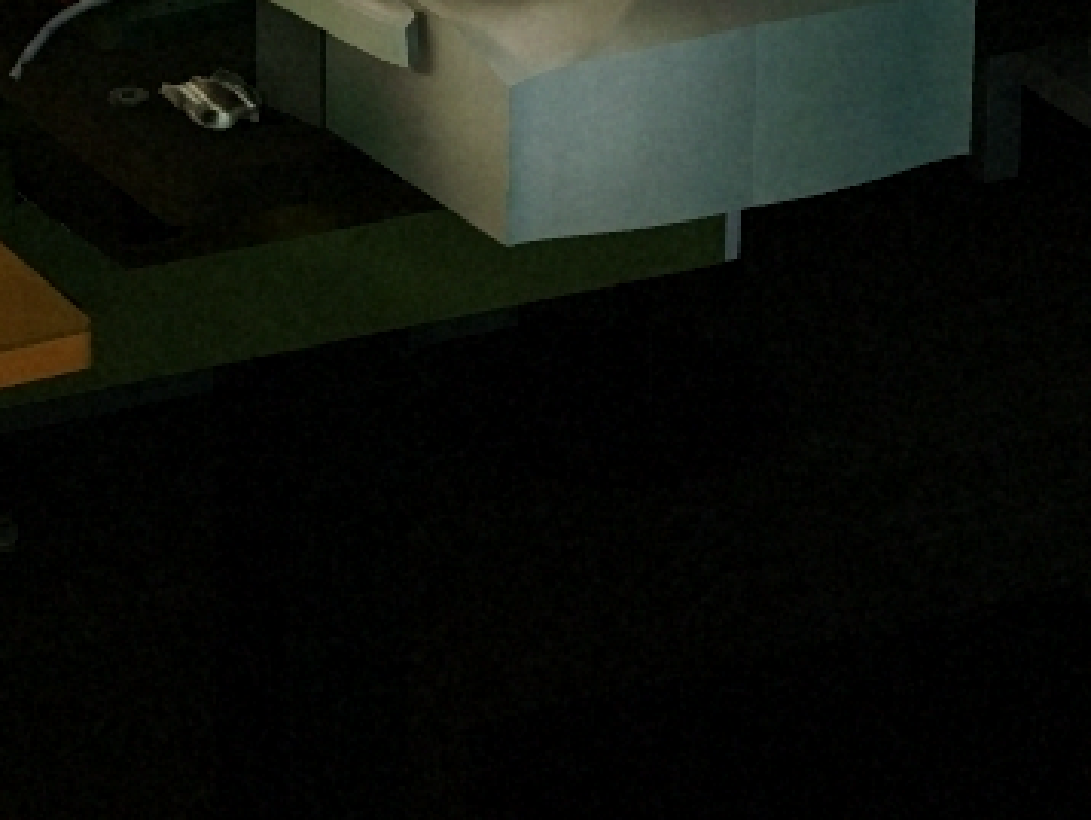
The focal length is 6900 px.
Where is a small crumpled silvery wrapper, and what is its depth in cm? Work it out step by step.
Position in the image: (217, 105)
Endpoints: (183, 112), (255, 89)
Apparent size = √((255 - 183)² + (112 - 89)²) = 76 px
Actual size ≈ 3.6 cm
Distance = focal length · actual size / apparent size = 6900 · 3.6 / 76 = 326.8 cm
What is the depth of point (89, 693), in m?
4.403
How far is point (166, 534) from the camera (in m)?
4.613
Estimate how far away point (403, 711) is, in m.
3.576
